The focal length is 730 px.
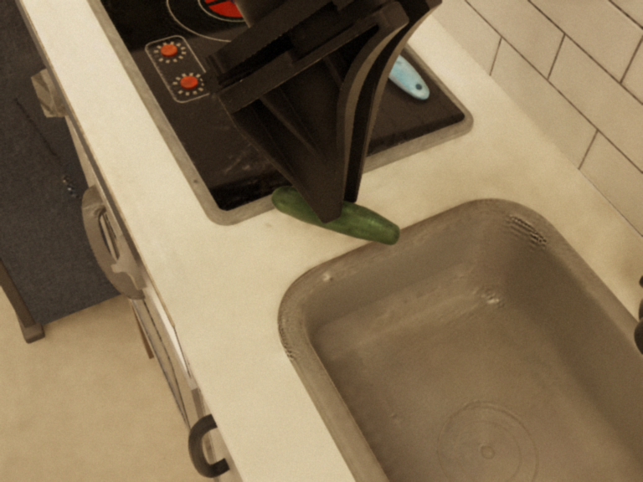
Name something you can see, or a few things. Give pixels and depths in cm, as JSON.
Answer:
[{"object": "green vegetable", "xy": [282, 199], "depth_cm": 39.9}, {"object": "spatula", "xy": [405, 71], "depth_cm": 50.4}]

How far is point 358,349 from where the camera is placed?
1.537 ft

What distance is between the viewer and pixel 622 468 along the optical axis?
42.4 cm

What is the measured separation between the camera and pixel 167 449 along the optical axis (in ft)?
3.435

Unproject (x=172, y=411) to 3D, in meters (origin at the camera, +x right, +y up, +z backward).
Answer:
(-0.220, -0.253, -1.081)

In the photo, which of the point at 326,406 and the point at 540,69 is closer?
the point at 326,406

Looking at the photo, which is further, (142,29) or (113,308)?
(113,308)

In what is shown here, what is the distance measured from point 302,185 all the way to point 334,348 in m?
0.130

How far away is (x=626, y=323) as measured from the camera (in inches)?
15.89

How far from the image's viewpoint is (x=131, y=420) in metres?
1.070

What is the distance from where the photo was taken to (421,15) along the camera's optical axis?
33.6cm

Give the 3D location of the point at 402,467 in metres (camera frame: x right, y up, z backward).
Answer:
(0.047, -0.132, -0.425)

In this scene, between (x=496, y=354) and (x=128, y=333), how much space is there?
0.804 m

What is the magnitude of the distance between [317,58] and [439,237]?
6.35 inches

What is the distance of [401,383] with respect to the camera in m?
0.456

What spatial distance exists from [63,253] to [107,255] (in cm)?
50.0

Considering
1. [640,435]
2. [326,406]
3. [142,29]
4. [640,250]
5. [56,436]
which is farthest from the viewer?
[56,436]

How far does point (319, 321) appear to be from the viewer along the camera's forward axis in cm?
44.9
